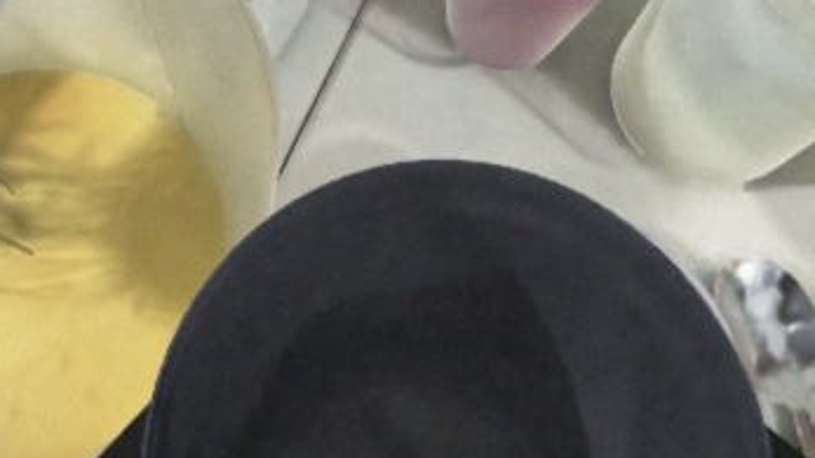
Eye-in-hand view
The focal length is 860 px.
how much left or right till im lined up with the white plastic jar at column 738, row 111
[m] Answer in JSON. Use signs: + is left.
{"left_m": -0.140}
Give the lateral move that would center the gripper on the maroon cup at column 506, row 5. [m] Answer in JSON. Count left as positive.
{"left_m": -0.049}
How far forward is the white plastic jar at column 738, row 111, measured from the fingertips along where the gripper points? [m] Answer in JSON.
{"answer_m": 0.209}
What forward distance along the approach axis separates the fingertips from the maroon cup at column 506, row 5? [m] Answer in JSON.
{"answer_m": 0.239}
